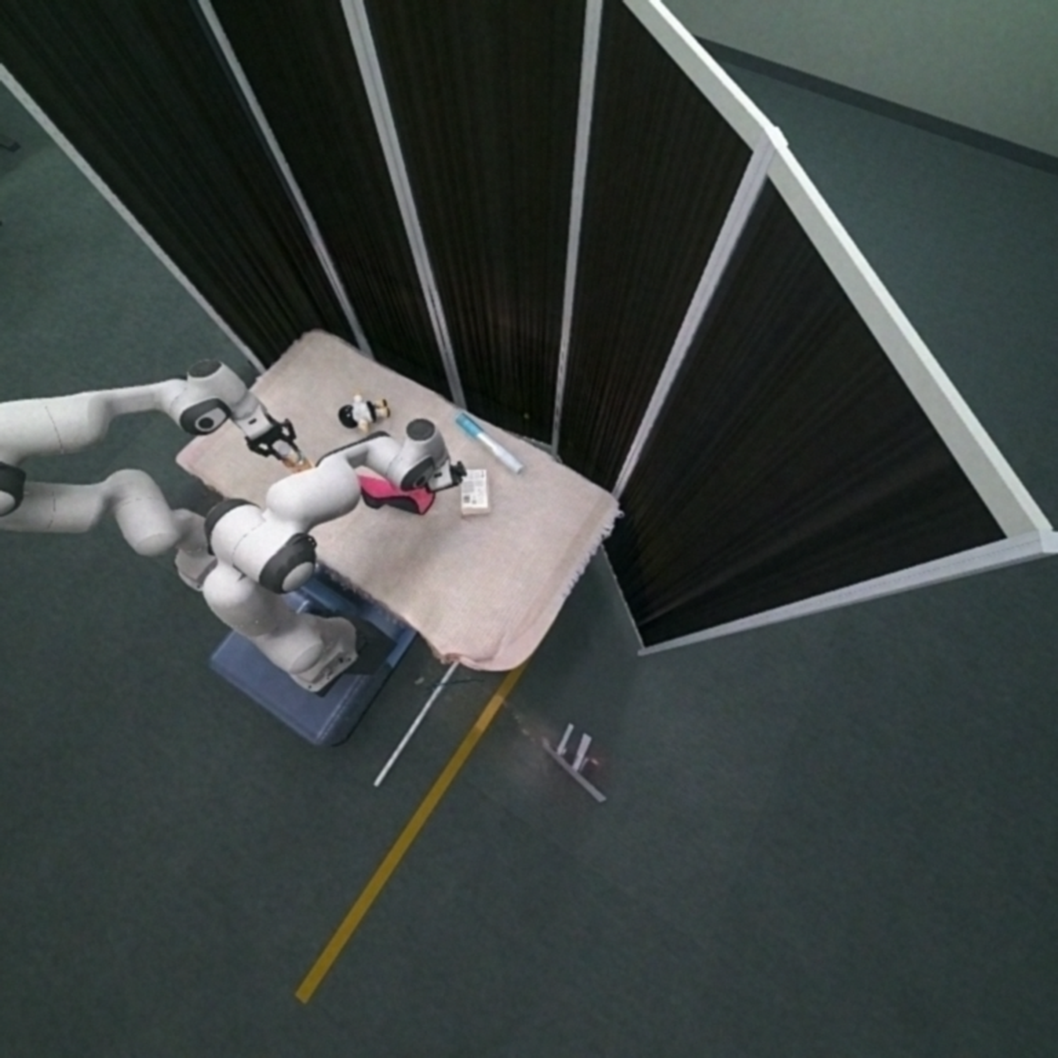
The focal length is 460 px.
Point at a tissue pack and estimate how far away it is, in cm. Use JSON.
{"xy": [473, 504], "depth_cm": 151.9}
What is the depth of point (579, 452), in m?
1.94
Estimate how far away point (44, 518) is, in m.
1.00
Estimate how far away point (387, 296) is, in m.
1.74
